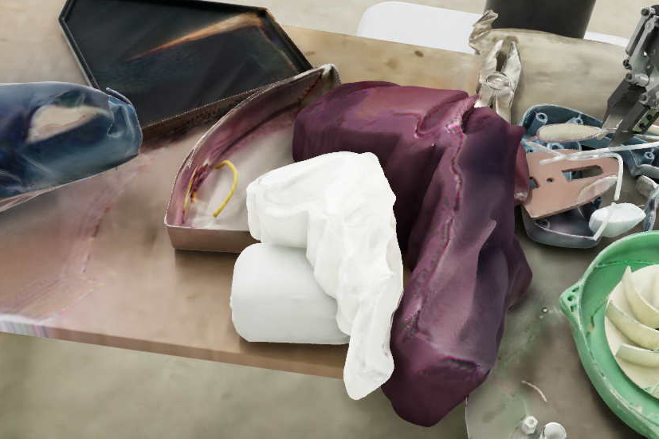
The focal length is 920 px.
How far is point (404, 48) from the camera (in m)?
0.989
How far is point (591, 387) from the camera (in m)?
0.743
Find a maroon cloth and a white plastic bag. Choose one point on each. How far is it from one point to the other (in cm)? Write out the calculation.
Maroon cloth: pixel (434, 163), depth ≈ 73.3 cm
White plastic bag: pixel (300, 272), depth ≈ 69.9 cm
Offset across the image ≈ 13.2 cm
Depth offset = 73.3 − 69.9 = 3.4 cm
Total distance = √(offset across the image² + depth offset²) = √(13.2² + 3.4²) = 13.6 cm
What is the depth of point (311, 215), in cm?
67.3
